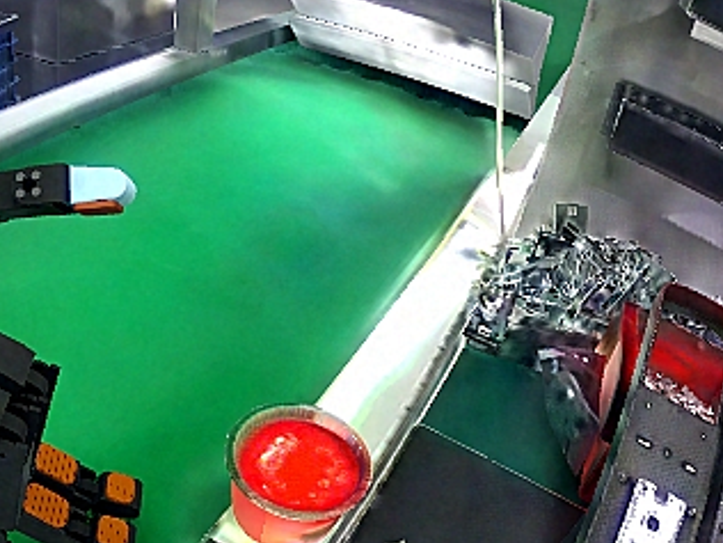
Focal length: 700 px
Say whether point (708, 211) is located less than 0.3 m from the camera that shot this.
No.

How much distance separates the camera from the red cup at (266, 466)?
The camera is separated from the red cup at (266, 466) by 0.330 m.

Point (339, 127) or point (277, 386): which one is nearer the camera?
In the depth comparison of point (339, 127) and point (277, 386), the closer one is point (277, 386).

Please report how much more distance separates the camera from point (30, 124) than from point (255, 312).
The depth gap between point (255, 312) and the farther point (30, 124) is 0.131 m.

Let me know the depth of point (470, 420).
The camera is separated from point (470, 420) by 0.506 m.

I want to know how far point (646, 19) is from the camera.
The z-distance from the camera to point (646, 19) is 0.531 m.

